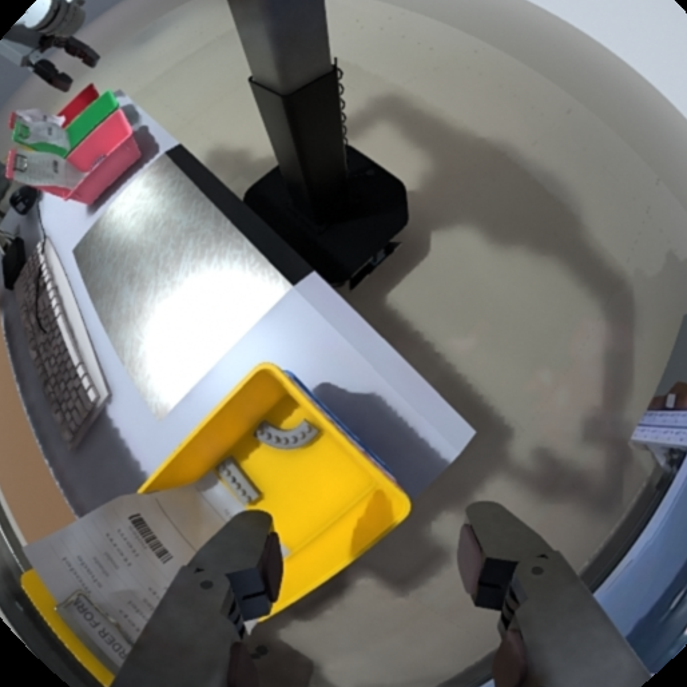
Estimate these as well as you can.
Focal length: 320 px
Which one is farther, camera-wise: the spot at (167, 382) or the green plastic bin at (87, 123)? Answer in a sentence. Comparing the green plastic bin at (87, 123) and the spot at (167, 382), the more distant object is the green plastic bin at (87, 123).
Estimate depth: the keyboard at (80, 388). Measure in m. No need to be exact. Answer in a sentence. Measured from the camera, the keyboard at (80, 388) is 0.37 meters away.
How far is the spot at (177, 213) located from the green plastic bin at (87, 123)? Measure in m. No need to be exact. Answer in a sentence. The green plastic bin at (87, 123) lies at a distance from the spot at (177, 213) of about 0.52 meters.
Please compute the straight-line distance between the spot at (250, 274) and the keyboard at (80, 388). Measure in m. No need to be exact. Answer in a sentence. The spot at (250, 274) and the keyboard at (80, 388) are 0.33 meters apart.
From the camera's point of view, is the spot at (171, 209) more than 0.77 meters away? Reply YES or NO. NO
When you look at this picture and think about how far things are from the camera, which would you say is nearer, the spot at (374, 193) or the spot at (177, 213)? Answer in a sentence. Comparing the spot at (374, 193) and the spot at (177, 213), the smaller distance from the camera belongs to the spot at (177, 213).
Which of the two, the spot at (322, 217) or the spot at (250, 274), is further from the camera? Answer in a sentence. In this photo, of the spot at (322, 217) and the spot at (250, 274), the more distant one is the spot at (322, 217).
Is the spot at (257, 651) nearer than 0.4 meters to the camera or not? Reply YES or NO. NO
